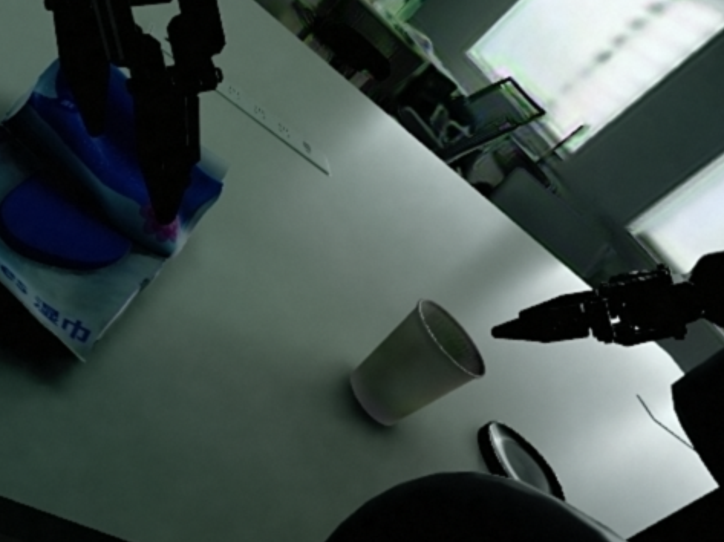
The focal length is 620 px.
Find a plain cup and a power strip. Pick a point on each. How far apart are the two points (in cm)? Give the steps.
Plain cup: at (424, 349), depth ≈ 45.9 cm
Power strip: at (276, 123), depth ≈ 82.9 cm
Difference in the image plane ≈ 25.2 cm
Depth difference = 82.9 - 45.9 = 37.0 cm
Total distance = √(difference in the image plane² + depth difference²) = √(25.2² + 37.0²) = 44.8 cm
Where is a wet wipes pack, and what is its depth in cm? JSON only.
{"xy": [34, 259], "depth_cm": 34.5}
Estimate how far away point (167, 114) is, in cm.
21.8
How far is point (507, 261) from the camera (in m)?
1.260
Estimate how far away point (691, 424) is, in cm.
19.1
